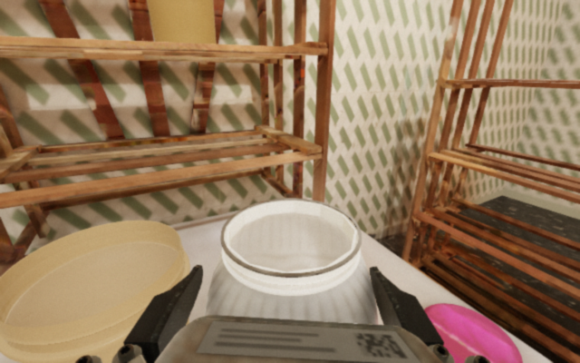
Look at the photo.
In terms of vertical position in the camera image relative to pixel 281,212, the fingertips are further down.
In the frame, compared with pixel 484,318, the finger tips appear higher.
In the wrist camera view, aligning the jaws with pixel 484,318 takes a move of 0.24 metres right and 0.15 metres down.
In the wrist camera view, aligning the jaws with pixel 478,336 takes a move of 0.22 metres right and 0.16 metres down.
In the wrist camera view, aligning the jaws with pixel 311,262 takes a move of 0.02 metres right and 0.04 metres down.
